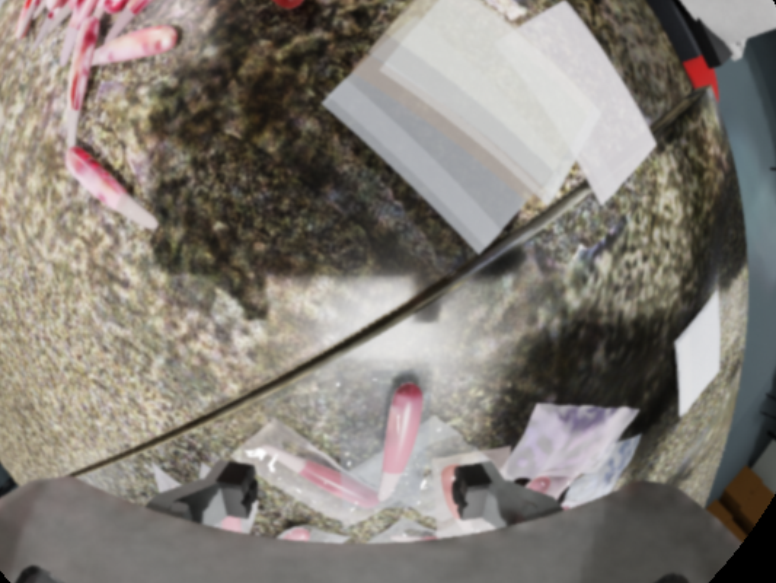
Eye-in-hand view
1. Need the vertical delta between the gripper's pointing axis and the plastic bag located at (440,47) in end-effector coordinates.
Should be 197 mm up.
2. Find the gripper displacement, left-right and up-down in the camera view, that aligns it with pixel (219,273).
81 mm left and 80 mm up in the gripper's own frame.
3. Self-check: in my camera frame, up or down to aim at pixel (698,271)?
That's a move up.
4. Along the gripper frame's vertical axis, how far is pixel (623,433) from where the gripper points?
The up/down move of the end effector in its own frame that lines it up with pixel (623,433) is 76 mm down.
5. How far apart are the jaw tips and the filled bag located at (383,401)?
I'd put it at 68 mm.
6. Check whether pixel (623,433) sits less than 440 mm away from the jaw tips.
Yes.
